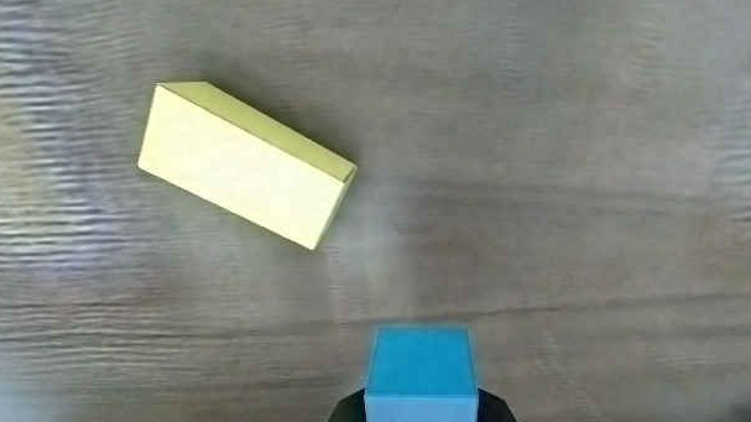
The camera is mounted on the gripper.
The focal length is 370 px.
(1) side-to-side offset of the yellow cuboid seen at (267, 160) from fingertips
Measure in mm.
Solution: left by 50 mm
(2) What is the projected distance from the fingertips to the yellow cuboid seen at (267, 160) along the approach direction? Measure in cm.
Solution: approx. 2.6 cm
